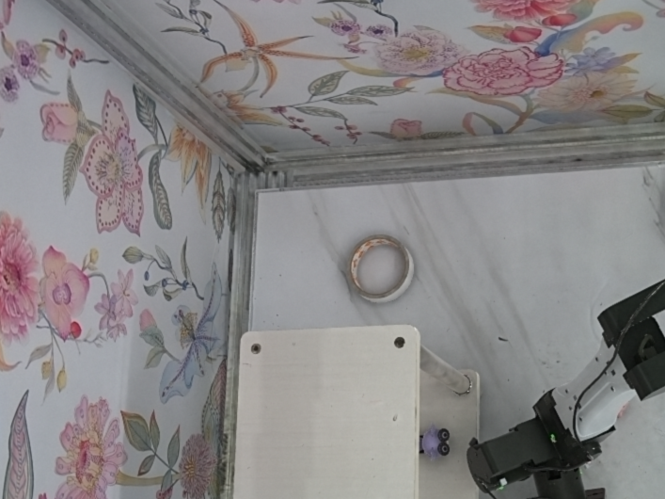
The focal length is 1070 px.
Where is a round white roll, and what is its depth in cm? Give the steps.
Position in the image: (393, 241)
Edges: (356, 244), (404, 292)
Span in pixels = √((404 − 356)² + (292 − 244)²) = 68 px
True span ≈ 9.5 cm
Depth = focal length × true span / span in pixels = 1070 × 9.5 / 68 = 149.5 cm
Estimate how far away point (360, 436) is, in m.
1.095
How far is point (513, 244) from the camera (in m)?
1.461
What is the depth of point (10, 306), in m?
1.101
